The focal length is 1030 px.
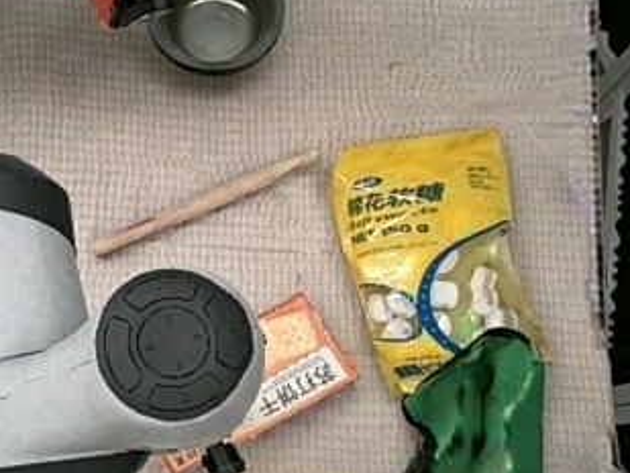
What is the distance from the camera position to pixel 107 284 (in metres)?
0.975

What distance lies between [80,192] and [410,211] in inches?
12.50

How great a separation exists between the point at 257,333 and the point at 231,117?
575 mm

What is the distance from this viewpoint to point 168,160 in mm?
1008

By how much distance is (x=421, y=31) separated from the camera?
106.2cm

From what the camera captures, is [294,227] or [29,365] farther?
[294,227]

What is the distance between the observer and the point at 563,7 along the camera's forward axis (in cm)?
108.3

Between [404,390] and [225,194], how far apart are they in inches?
9.90

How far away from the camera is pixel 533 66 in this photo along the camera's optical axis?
1.066 meters

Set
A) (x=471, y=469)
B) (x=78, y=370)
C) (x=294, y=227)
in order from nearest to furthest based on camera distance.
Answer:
(x=78, y=370)
(x=471, y=469)
(x=294, y=227)

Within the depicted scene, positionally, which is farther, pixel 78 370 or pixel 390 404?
pixel 390 404

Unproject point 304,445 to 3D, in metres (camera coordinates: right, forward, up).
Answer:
(-0.010, 0.961, -0.197)

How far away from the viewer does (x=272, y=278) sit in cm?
99.3

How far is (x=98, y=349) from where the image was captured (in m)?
0.441

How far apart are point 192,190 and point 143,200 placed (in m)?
0.049

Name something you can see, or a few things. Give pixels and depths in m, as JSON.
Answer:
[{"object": "yellow marshmallow bag", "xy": [447, 233], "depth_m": 0.966}, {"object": "wooden stick", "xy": [192, 206], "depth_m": 0.984}]

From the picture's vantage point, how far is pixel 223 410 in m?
0.454

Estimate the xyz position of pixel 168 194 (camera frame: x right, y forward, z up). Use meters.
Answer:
(-0.144, 1.000, 0.041)
